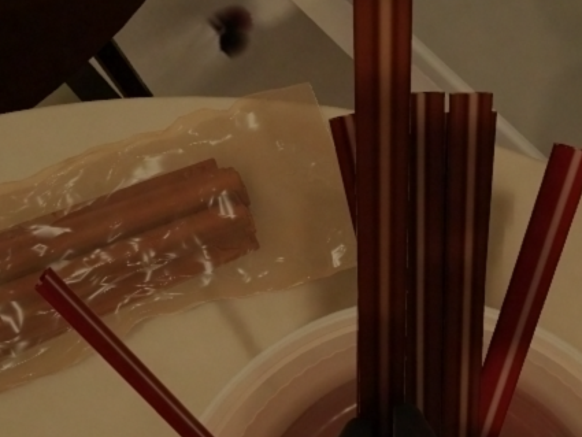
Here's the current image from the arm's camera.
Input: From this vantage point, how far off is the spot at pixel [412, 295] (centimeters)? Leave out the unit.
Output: 11.9
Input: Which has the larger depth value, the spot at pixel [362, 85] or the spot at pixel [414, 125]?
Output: spot at pixel [414, 125]
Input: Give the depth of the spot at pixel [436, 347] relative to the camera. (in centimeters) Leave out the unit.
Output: 12.2
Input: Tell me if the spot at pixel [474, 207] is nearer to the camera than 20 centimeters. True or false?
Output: True
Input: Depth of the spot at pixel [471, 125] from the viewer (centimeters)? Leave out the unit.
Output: 11.2
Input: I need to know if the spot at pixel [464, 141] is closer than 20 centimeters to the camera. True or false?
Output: True
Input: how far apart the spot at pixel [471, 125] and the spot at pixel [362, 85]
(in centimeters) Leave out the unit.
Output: 3.1
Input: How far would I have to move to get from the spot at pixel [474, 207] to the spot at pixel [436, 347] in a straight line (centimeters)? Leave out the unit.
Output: 2.3
